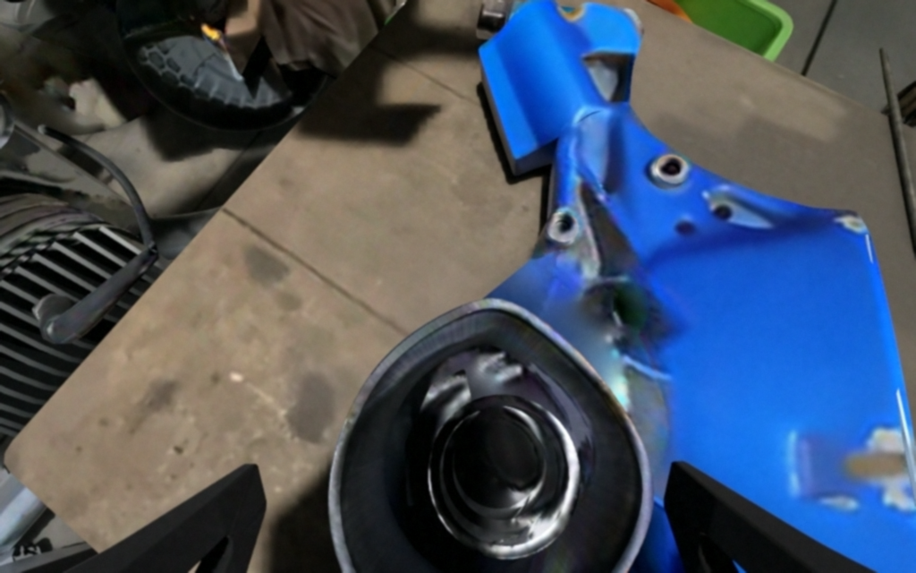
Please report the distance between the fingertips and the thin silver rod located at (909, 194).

about 284 mm

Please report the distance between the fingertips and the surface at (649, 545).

about 84 mm

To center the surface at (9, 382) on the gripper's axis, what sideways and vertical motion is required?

253 mm left and 57 mm down

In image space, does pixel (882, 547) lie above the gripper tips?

no

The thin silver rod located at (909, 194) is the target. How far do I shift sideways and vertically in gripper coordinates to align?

236 mm right and 43 mm up

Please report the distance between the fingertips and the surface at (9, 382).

about 287 mm

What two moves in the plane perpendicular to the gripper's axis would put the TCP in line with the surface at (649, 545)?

62 mm right and 51 mm down

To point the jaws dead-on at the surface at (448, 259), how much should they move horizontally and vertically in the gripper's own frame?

7 mm left and 12 mm up

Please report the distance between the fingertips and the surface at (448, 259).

about 135 mm

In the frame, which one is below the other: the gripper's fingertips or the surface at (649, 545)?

the surface at (649, 545)

